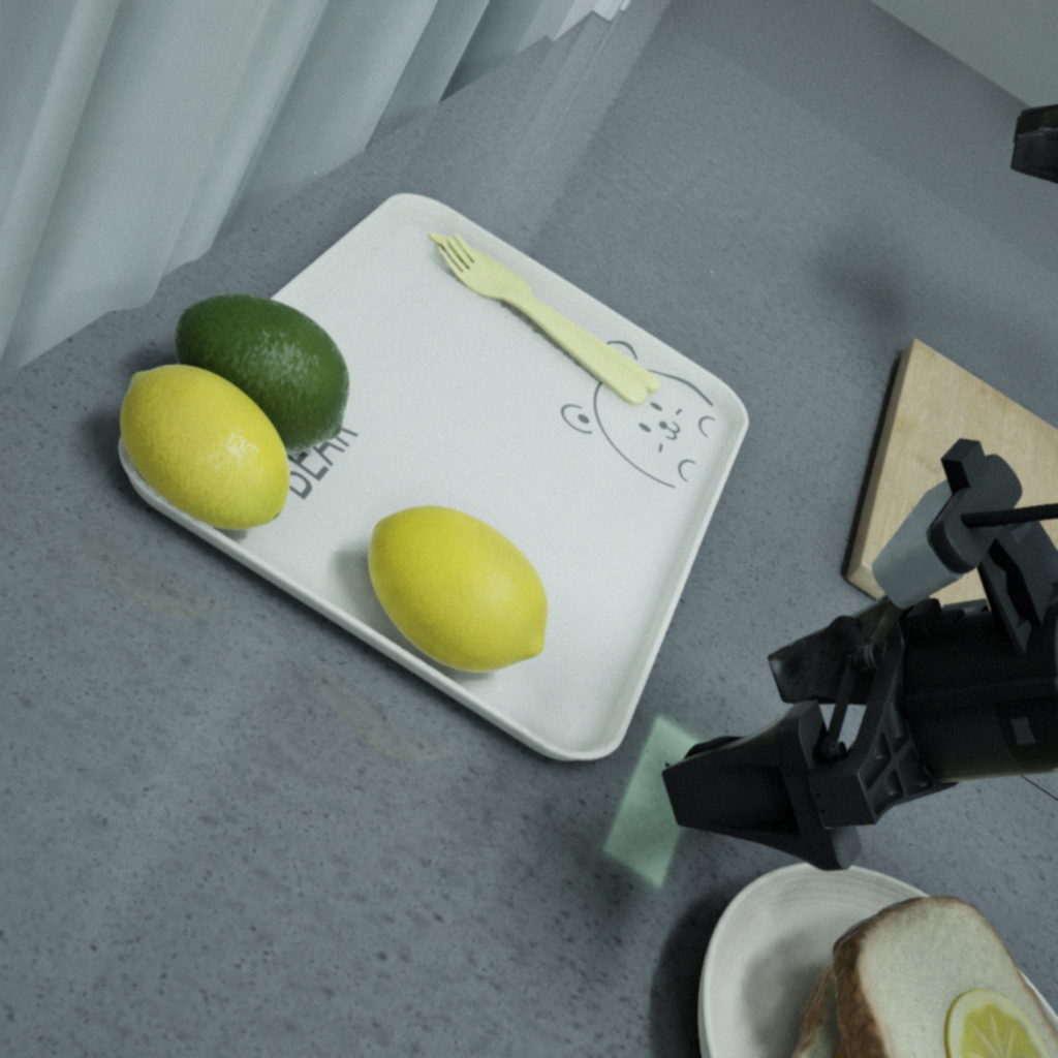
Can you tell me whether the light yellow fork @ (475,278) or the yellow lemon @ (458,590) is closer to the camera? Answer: Of the light yellow fork @ (475,278) and the yellow lemon @ (458,590), the camera is closer to the yellow lemon.
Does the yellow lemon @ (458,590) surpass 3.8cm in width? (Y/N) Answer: Y
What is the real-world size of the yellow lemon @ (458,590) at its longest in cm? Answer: A ruler laid along the yellow lemon @ (458,590) would read about 8.8cm.
